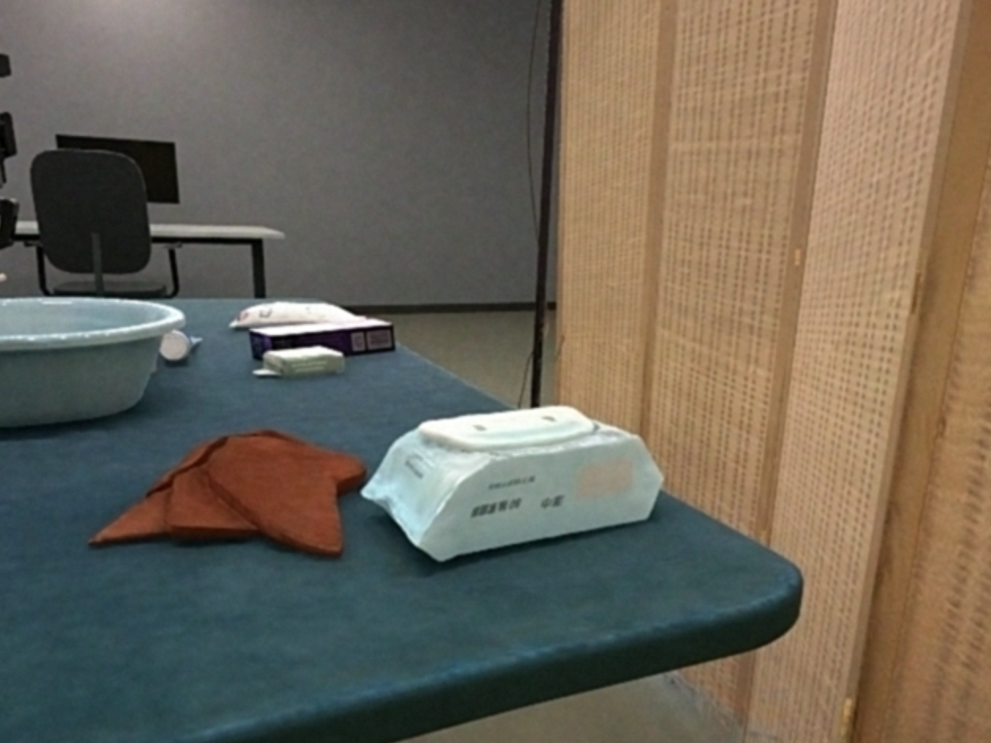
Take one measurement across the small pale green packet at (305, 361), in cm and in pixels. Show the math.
Actual size: about 9.1 cm
Edge pixels: (264, 366), (342, 358)
Size in the image = sqrt((342 - 264)^2 + (366 - 358)^2) = 78 px
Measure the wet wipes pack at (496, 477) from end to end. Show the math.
Actual size: about 18.7 cm
Edge pixels: (377, 502), (646, 448)
Size in the image = sqrt((646 - 377)^2 + (502 - 448)^2) = 274 px
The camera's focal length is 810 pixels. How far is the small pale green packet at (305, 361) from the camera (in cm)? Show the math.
Distance = focal length * actual size / size in the image = 810 * 9.1 / 78 = 94.5 cm
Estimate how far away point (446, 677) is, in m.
0.38
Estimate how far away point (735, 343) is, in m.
1.39
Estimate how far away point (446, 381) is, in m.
0.97
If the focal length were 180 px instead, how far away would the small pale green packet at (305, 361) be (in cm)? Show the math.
Distance = focal length * actual size / size in the image = 180 * 9.1 / 78 = 21.0 cm
